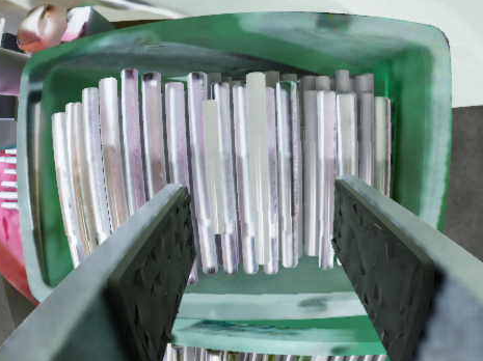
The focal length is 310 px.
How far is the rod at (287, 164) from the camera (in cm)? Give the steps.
Actual span ≈ 12.7 cm
Edges: (285, 81), (291, 267)
Apparent span = √((291 − 285)² + (267 − 81)²) = 186 px
Depth = focal length × actual span / apparent span = 310 × 12.7 / 186 = 21.2 cm
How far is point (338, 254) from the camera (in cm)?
8.7
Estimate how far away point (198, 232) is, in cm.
21.1
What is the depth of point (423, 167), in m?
0.183
